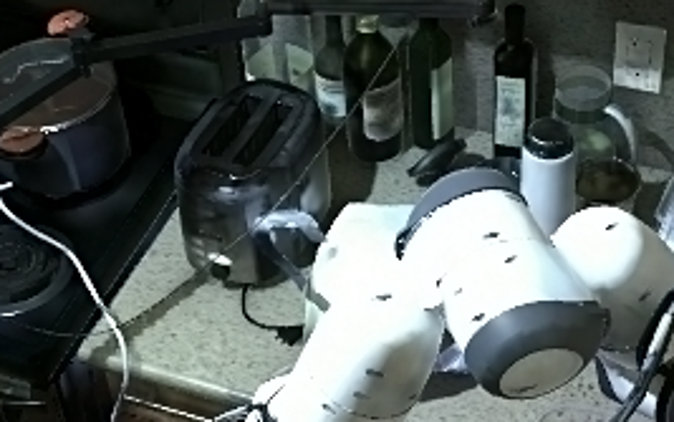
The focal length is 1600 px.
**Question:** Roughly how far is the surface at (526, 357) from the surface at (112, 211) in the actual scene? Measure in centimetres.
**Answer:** 118 cm

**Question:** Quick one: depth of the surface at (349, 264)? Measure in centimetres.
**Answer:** 209 cm

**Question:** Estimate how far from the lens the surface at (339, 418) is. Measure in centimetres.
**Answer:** 140 cm

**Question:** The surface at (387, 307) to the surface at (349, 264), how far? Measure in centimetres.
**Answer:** 74 cm

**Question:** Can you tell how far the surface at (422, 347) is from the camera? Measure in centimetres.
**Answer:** 136 cm

